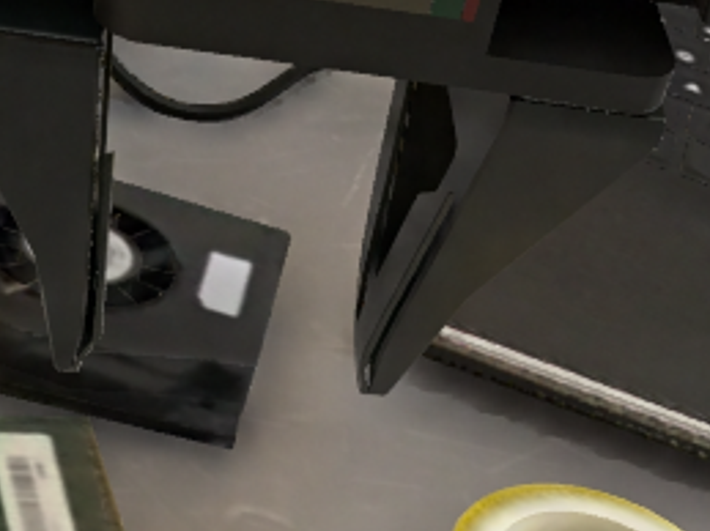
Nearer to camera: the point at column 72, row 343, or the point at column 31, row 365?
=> point at column 72, row 343
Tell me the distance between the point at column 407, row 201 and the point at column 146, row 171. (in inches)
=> 6.1
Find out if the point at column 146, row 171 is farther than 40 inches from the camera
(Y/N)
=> N
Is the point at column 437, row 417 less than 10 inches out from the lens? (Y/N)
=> N
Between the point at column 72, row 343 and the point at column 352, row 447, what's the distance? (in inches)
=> 4.0
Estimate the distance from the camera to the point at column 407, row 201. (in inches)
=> 11.9
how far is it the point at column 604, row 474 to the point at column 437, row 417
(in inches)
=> 1.4
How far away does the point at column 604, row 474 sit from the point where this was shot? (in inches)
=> 15.5
